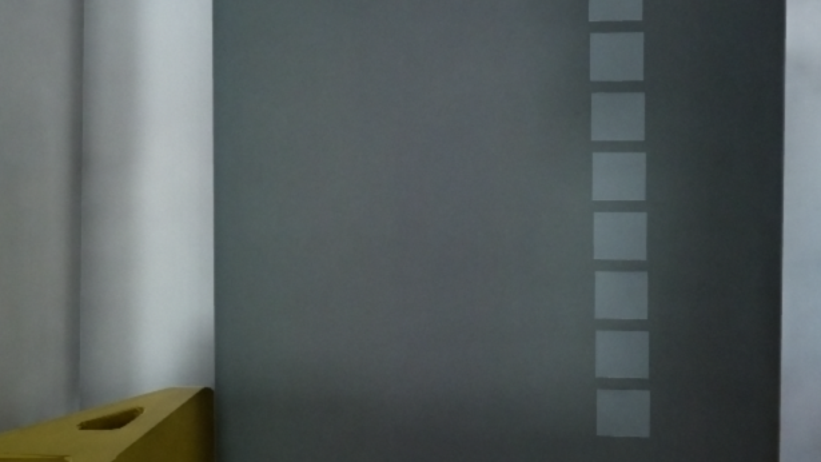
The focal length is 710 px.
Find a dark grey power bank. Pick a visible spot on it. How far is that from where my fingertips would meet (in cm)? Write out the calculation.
Where the fingertips would meet: pixel (521, 420), depth ≈ 9.5 cm
Dark grey power bank: pixel (518, 34), depth ≈ 8.4 cm
Ahead = object depth - fingertip depth = 8.4 - 9.5 = -1.1 cm
Right of the fingertips ≈ -0.1 cm
Down from the fingertips ≈ -4.9 cm
Total distance = sqrt(ahead^2 + right^2 + down^2) = sqrt((-1.1)^2 + (-0.1)^2 + (-4.9)^2) = 5.0 cm
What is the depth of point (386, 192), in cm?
8.6
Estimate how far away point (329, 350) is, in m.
0.09
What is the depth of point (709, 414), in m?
0.08
